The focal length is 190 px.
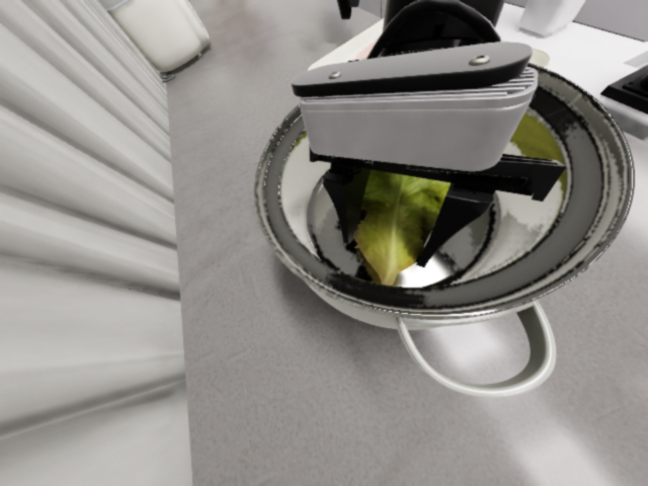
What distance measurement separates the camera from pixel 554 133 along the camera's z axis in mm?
136

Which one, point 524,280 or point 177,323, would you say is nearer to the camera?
point 524,280

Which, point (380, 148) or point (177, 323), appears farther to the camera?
point (177, 323)

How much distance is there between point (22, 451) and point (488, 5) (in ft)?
1.254

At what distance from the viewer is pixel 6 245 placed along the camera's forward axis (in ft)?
0.569

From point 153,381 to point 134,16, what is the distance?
3.100 ft

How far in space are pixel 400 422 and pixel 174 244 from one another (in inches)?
16.82

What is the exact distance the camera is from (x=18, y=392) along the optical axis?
0.143m

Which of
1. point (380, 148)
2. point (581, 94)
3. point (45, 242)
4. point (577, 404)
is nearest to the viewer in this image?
point (380, 148)

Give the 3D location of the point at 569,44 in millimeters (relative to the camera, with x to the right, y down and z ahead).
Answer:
(539, -437, 428)

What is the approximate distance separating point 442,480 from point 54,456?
30.7cm

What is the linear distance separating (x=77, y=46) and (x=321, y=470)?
2.557 feet

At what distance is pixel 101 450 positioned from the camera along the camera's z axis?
0.545 feet

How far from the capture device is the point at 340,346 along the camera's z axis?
0.226m

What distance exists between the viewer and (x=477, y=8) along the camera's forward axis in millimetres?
85

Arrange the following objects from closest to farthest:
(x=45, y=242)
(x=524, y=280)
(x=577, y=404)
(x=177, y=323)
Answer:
(x=524, y=280) → (x=577, y=404) → (x=45, y=242) → (x=177, y=323)

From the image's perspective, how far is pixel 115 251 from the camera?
256mm

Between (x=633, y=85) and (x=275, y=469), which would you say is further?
(x=633, y=85)

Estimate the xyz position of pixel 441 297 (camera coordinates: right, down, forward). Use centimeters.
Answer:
(6.6, 3.0, 11.0)

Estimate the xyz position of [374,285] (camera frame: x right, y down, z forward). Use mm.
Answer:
(31, 26, 122)

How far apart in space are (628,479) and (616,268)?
6.78 inches

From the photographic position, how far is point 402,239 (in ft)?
0.590

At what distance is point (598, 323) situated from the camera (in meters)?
0.183
